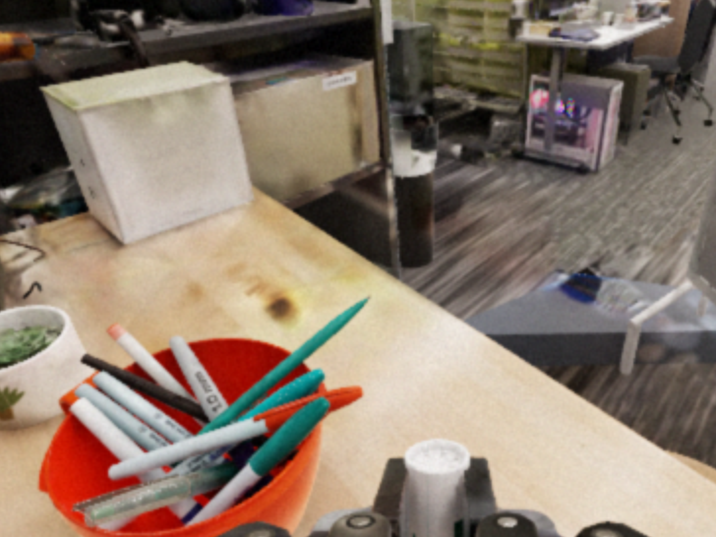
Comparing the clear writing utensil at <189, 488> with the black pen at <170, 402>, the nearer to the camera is the clear writing utensil.
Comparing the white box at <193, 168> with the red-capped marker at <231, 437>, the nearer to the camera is the red-capped marker.
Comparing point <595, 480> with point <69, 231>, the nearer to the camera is point <595, 480>.
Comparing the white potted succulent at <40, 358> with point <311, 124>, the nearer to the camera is the white potted succulent at <40, 358>.
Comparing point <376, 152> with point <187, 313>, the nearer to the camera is point <187, 313>.
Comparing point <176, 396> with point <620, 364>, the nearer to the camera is point <176, 396>.
